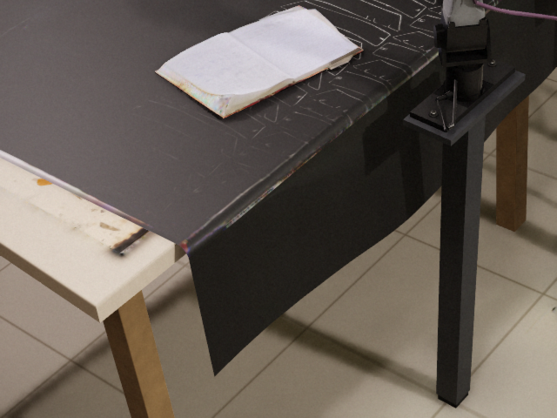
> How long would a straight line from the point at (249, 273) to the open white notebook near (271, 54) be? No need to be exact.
I'd say 0.4 meters.
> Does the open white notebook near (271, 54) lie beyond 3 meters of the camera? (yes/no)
No.
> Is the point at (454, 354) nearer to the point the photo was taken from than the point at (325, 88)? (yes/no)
No.
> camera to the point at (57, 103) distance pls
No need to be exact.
About 2.1 meters from the camera.
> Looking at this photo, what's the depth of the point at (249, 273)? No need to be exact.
Depth: 2.0 meters.
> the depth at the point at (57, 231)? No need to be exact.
1.9 meters, roughly.
